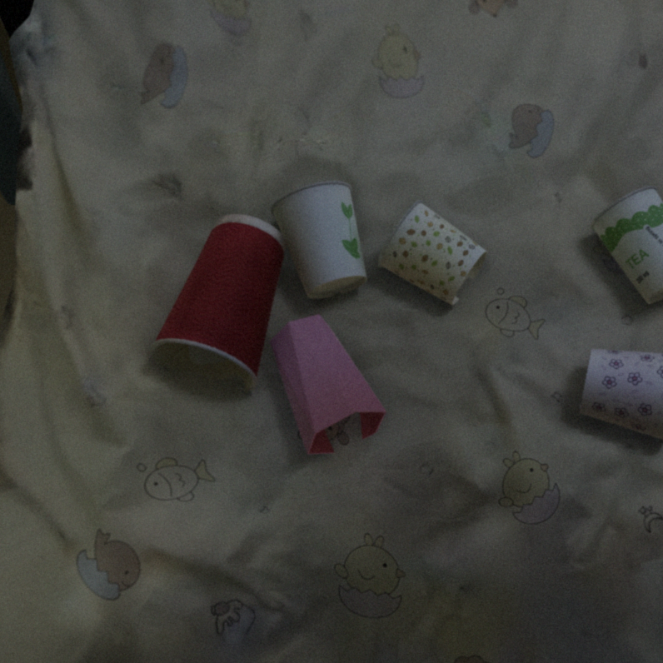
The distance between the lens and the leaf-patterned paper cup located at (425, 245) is 800mm.
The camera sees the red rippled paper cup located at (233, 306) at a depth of 767mm.
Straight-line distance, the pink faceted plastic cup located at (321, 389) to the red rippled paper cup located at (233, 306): 96mm.
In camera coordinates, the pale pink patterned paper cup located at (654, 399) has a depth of 740mm.
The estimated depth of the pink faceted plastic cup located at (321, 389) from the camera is 751mm.
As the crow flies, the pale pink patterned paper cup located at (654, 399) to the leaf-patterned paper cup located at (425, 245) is 219mm.
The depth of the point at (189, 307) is 766mm.
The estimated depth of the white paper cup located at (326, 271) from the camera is 799mm.
